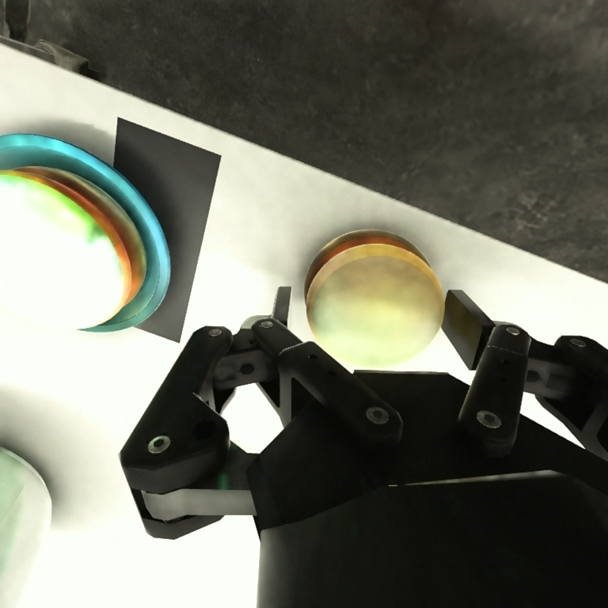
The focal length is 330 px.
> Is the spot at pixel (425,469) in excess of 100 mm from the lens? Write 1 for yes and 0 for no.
0
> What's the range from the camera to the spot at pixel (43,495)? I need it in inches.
9.7 in
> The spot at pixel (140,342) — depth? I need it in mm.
199 mm
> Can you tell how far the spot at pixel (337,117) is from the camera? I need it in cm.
82.9 cm
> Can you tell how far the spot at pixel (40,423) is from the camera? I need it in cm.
23.4 cm
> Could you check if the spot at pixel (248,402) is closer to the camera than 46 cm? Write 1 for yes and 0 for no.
1
